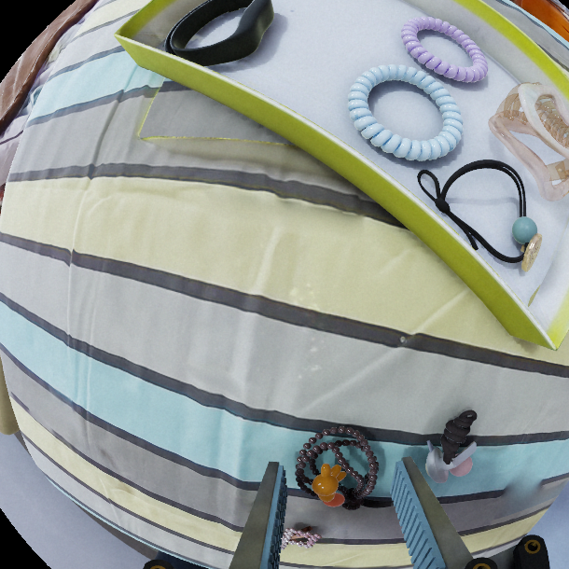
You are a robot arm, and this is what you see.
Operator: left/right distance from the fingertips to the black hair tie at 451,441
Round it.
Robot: Right by 6 cm.
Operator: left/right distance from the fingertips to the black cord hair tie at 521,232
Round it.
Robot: Right by 9 cm.
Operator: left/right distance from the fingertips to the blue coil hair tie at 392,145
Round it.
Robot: Right by 2 cm.
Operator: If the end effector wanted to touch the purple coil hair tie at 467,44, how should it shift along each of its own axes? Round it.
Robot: Right by 8 cm; up by 24 cm; forward by 1 cm.
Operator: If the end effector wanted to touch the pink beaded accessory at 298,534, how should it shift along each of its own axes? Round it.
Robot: Left by 2 cm; down by 7 cm; forward by 1 cm.
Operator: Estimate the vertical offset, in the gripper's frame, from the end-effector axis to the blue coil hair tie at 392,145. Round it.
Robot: Up by 15 cm.
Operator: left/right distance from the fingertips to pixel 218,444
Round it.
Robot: Left by 6 cm.
